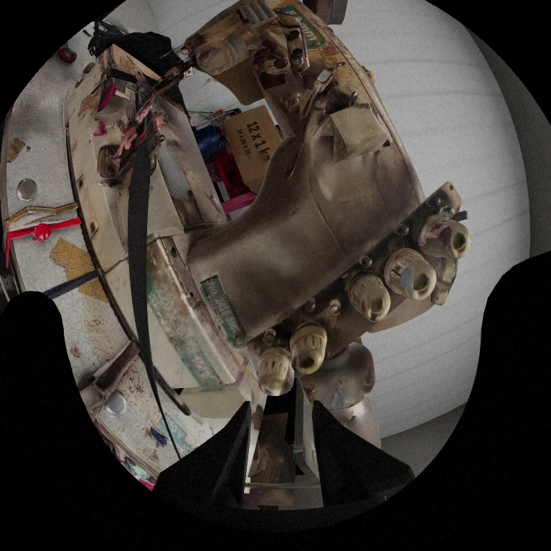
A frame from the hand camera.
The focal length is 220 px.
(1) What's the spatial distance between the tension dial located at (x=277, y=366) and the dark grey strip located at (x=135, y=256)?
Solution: 12.8 centimeters
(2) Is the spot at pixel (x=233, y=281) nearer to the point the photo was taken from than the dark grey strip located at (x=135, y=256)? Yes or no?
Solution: No
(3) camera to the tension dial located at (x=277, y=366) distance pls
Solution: 13.9 centimeters
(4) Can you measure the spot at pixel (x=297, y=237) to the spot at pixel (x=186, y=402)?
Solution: 23.0 centimeters
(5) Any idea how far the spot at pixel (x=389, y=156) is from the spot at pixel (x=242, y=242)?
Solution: 14.1 centimeters
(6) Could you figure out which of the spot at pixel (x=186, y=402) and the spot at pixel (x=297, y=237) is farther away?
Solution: The spot at pixel (x=186, y=402)
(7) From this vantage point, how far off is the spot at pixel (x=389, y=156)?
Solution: 13.5 centimeters
